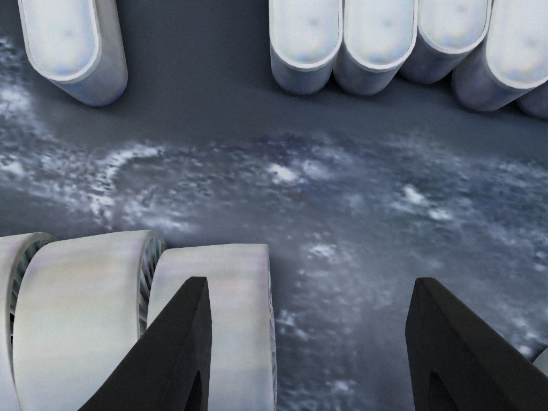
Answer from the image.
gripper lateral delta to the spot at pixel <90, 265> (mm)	left by 57
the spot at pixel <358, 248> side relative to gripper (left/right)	right
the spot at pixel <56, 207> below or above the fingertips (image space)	above
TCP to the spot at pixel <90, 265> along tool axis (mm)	43
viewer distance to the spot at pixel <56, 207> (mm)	207
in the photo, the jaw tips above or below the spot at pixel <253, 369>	above
